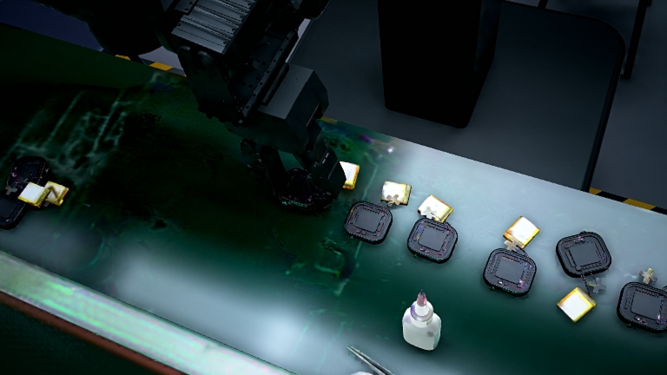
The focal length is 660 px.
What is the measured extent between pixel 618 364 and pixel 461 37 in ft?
1.649

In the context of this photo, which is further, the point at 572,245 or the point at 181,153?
the point at 181,153

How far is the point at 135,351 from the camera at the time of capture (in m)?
0.653

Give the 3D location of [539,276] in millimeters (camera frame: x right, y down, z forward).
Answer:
(201, 87, 639)

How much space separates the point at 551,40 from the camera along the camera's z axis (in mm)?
1179

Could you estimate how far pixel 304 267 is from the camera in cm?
67.3

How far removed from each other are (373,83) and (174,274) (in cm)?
61.2

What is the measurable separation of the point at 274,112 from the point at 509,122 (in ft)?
2.197

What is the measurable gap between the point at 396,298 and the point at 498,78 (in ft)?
2.068

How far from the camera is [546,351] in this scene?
60.3cm

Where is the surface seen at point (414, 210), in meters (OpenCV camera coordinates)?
(0.086, 0.024, 0.691)

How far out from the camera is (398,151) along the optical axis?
729 mm

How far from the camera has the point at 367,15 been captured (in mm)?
1261

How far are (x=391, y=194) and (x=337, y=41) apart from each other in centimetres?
61.2

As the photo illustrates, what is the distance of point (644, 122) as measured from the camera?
1449 millimetres

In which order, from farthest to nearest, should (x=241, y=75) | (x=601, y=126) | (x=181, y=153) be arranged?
(x=601, y=126), (x=181, y=153), (x=241, y=75)

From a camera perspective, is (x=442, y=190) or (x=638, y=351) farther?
(x=442, y=190)

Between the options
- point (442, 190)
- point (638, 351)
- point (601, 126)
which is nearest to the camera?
point (638, 351)

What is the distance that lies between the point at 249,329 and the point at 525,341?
0.867 feet

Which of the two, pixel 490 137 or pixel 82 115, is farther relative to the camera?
pixel 490 137

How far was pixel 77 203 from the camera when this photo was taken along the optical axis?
744 mm

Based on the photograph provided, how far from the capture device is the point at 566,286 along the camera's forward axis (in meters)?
0.631

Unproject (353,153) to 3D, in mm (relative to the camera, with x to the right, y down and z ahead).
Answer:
(22, -38, 735)
